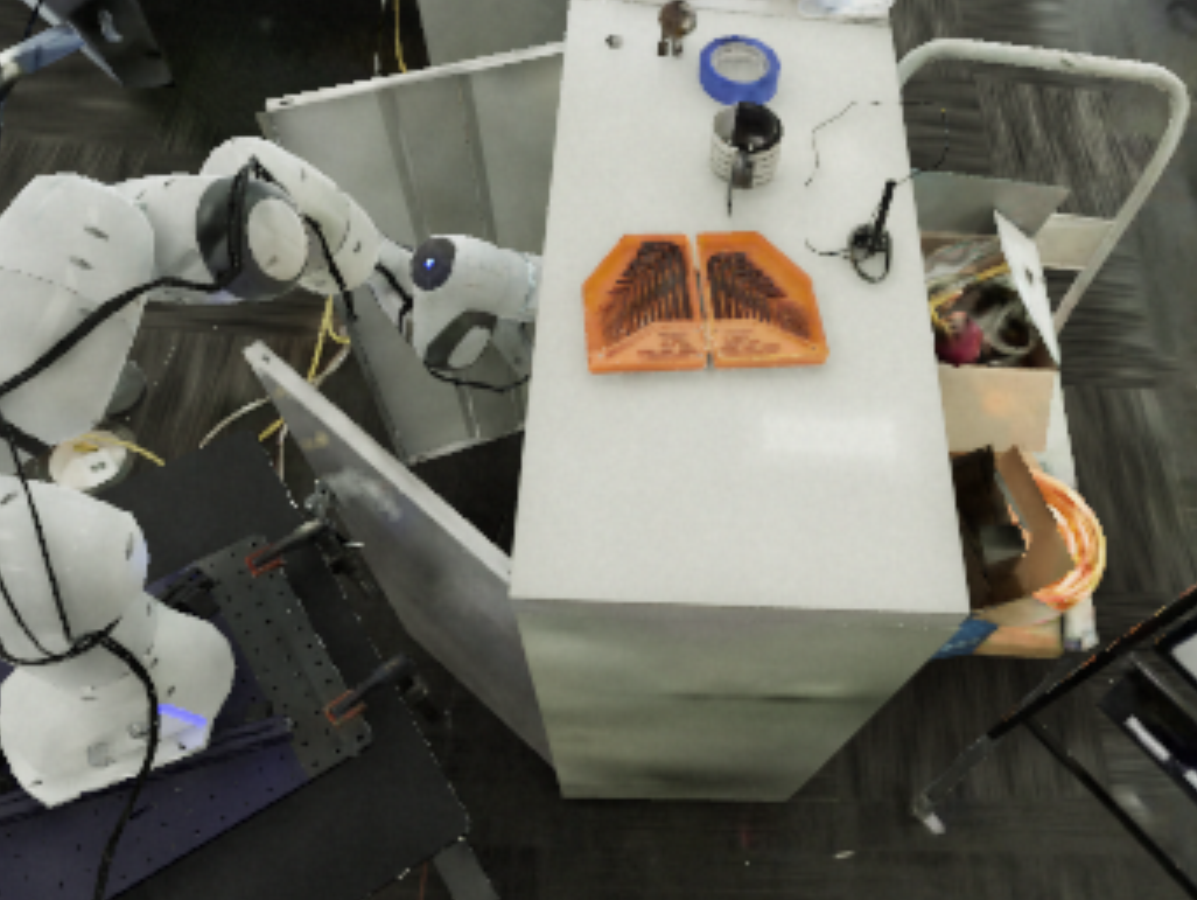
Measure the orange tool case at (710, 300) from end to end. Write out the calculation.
Real size: about 27.1 cm
Edge pixels: (584, 306), (815, 296)
Apparent size = sqrt((815 - 584)^2 + (306 - 296)^2) = 231 px
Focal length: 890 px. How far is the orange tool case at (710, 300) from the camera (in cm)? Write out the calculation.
Depth = focal length * real size / apparent size = 890 * 27.1 / 231 = 104.4 cm
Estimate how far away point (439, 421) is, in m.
1.92
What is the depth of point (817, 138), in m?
1.17
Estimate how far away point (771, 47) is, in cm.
124.4
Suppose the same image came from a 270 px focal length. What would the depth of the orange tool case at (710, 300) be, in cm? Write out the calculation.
Depth = focal length * real size / apparent size = 270 * 27.1 / 231 = 31.7 cm
